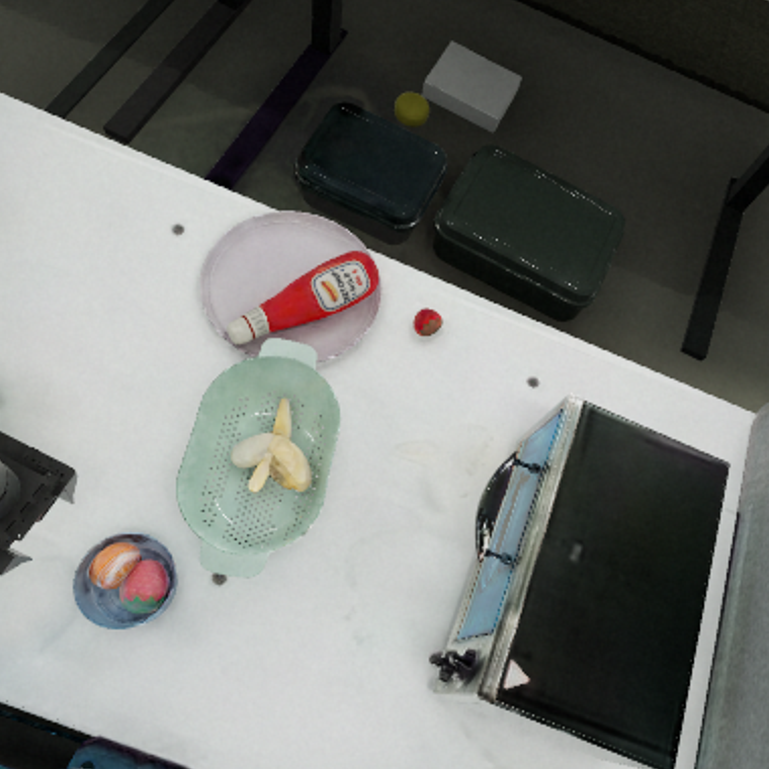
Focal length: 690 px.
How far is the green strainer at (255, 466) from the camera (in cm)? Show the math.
True size ≈ 31.1 cm
Edges: (228, 576), (287, 340)
Size in the image = sqrt((287 - 228)^2 + (576 - 340)^2) = 243 px
Distance = focal length * true size / size in the image = 690 * 31.1 / 243 = 88.3 cm
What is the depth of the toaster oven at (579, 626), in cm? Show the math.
True size ≈ 38.1 cm
Edges: (544, 738), (642, 425)
Size in the image = sqrt((642 - 544)^2 + (738 - 425)^2) = 328 px
Distance = focal length * true size / size in the image = 690 * 38.1 / 328 = 80.1 cm
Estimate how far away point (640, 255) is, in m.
1.996
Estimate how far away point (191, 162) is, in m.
1.785
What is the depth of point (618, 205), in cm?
205.1
